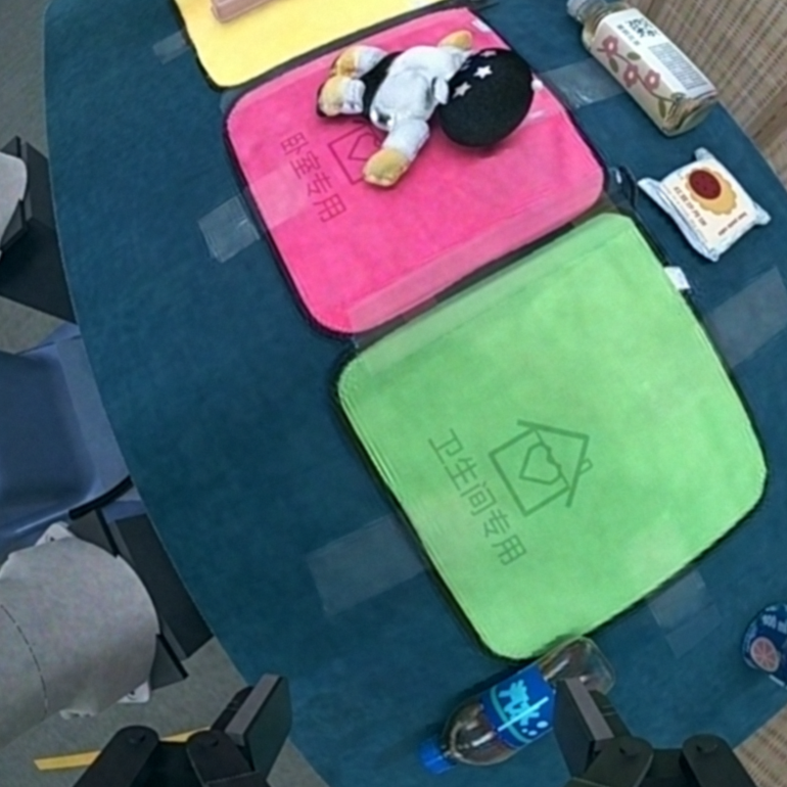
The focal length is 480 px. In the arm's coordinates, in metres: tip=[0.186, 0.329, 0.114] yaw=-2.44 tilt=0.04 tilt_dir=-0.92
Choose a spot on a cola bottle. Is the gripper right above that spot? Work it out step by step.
Cola bottle: at (530, 697)
Going straight down, the gripper lands at: (429, 553)
Gap right in the image ≈ 0.073 m
Gap up in the image ≈ -0.105 m
Image right, in the arm's axes = (cos(yaw), sin(yaw)) = (cos(-2.44), sin(-2.44)) = (-0.764, -0.645)
Image up, in the arm's axes = (-sin(yaw), cos(yaw)) = (0.645, -0.764)
Move = gap right × image right + gap up × image up = 0.073 × (-0.764, -0.645) + (-0.105) × (0.645, -0.764) = (-0.123, 0.033) m
Target = tip + move = (0.186, 0.329) + (-0.123, 0.033) = (0.063, 0.362) m
Distance to move = √((-0.123)² + 0.033²) = 0.127 m
Lined up (within 0.02 m)? 0.127 ≥ 0.02, so no
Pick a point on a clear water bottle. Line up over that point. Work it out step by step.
Clear water bottle: at (778, 649)
Going straight down, the gripper lands at: (429, 553)
Gap right in the image ≈ 0.289 m
Gap up in the image ≈ -0.104 m
Image right, in the arm's axes = (cos(yaw), sin(yaw)) = (cos(-2.44), sin(-2.44)) = (-0.764, -0.645)
Image up, in the arm's axes = (-sin(yaw), cos(yaw)) = (0.645, -0.764)
Move = gap right × image right + gap up × image up = 0.289 × (-0.764, -0.645) + (-0.104) × (0.645, -0.764) = (-0.288, -0.107) m
Target = tip + move = (0.186, 0.329) + (-0.288, -0.107) = (-0.102, 0.222) m
Distance to move = √((-0.288)² + (-0.107)²) = 0.307 m
Already lined up (within 0.02 m)? 0.307 ≥ 0.02, so no
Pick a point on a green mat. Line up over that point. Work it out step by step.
Green mat: at (583, 360)
Going straight down, the gripper lands at: (429, 553)
Gap right in the image ≈ 0.120 m
Gap up in the image ≈ 0.146 m
Image right, in the arm's axes = (cos(yaw), sin(yaw)) = (cos(-2.44), sin(-2.44)) = (-0.764, -0.645)
Image up, in the arm's axes = (-sin(yaw), cos(yaw)) = (0.645, -0.764)
Move = gap right × image right + gap up × image up = 0.120 × (-0.764, -0.645) + 0.146 × (0.645, -0.764) = (0.002, -0.189) m
Target = tip + move = (0.186, 0.329) + (0.002, -0.189) = (0.188, 0.140) m
Distance to move = √(0.002² + (-0.189)²) = 0.189 m
Already lined up (within 0.02 m)? 0.189 ≥ 0.02, so no
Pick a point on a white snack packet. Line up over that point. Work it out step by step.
White snack packet: at (715, 218)
Going straight down, the gripper lands at: (429, 553)
Gap right in the image ≈ 0.257 m
Gap up in the image ≈ 0.274 m
Image right, in the arm's axes = (cos(yaw), sin(yaw)) = (cos(-2.44), sin(-2.44)) = (-0.764, -0.645)
Image up, in the arm's axes = (-sin(yaw), cos(yaw)) = (0.645, -0.764)
Move = gap right × image right + gap up × image up = 0.257 × (-0.764, -0.645) + 0.274 × (0.645, -0.764) = (-0.020, -0.375) m
Target = tip + move = (0.186, 0.329) + (-0.020, -0.375) = (0.166, -0.046) m
Distance to move = √((-0.020)² + (-0.375)²) = 0.376 m
Already lined up (within 0.02 m)? 0.376 ≥ 0.02, so no
